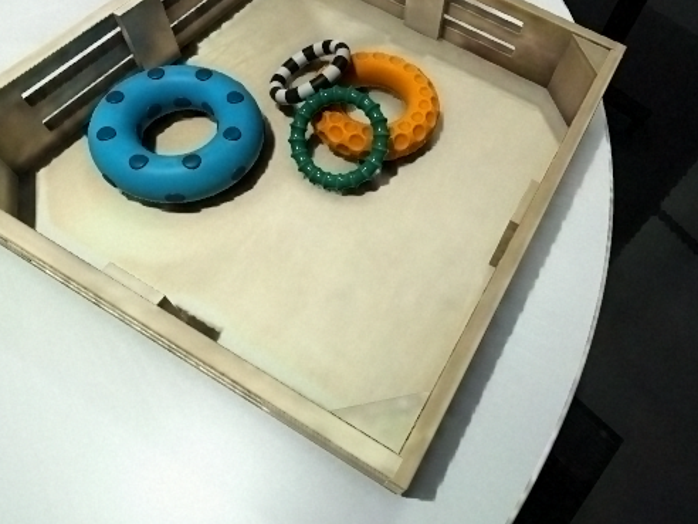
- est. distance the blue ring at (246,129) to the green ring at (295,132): 2.8 centimeters.
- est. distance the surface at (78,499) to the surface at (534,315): 23.6 centimeters.
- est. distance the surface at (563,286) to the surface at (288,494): 18.5 centimeters.
